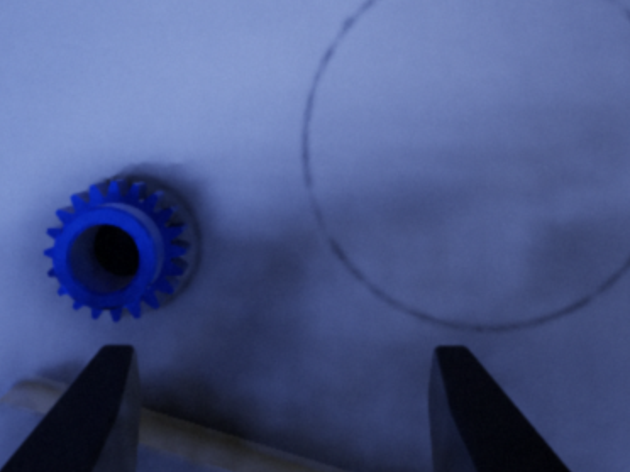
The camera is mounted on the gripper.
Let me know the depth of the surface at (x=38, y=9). 17.0 cm
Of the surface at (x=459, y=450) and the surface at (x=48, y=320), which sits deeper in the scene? The surface at (x=48, y=320)
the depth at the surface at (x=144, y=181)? 17.3 cm
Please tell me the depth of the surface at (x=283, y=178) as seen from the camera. 17.4 cm
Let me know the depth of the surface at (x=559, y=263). 17.7 cm
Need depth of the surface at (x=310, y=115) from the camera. 17.3 cm
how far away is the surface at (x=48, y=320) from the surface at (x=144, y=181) 2.9 cm
